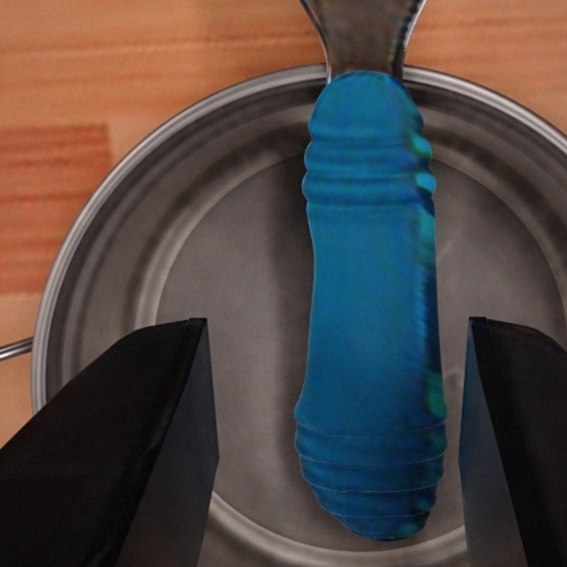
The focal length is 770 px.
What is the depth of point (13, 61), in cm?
14.2
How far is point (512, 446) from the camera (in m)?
0.076
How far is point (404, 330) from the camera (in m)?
0.116
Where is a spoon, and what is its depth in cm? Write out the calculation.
Location: (383, 376)
Edge pixels: (314, 271), (436, 271)
Size in the image = 436 - 314 = 122 px
Actual size ≈ 1.8 cm
Distance from the camera = focal length * actual size / size in the image = 770 * 1.8 / 122 = 11.4 cm
